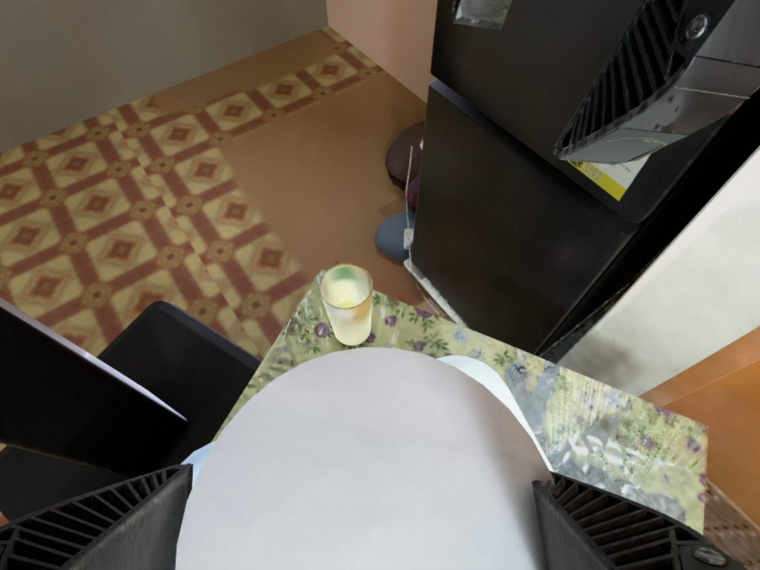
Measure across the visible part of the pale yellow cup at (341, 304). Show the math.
Physical span: about 6.2 cm
Endpoints: (324, 304), (371, 304)
Apparent span = 371 - 324 = 47 px
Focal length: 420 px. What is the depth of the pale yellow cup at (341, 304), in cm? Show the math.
Depth = focal length * physical span / apparent span = 420 * 6.2 / 47 = 55.4 cm
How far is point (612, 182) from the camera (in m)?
0.671
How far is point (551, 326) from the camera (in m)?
1.016
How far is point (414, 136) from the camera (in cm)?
172.6
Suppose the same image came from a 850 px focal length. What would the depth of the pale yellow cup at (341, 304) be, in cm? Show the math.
Depth = focal length * physical span / apparent span = 850 * 6.2 / 47 = 112.1 cm
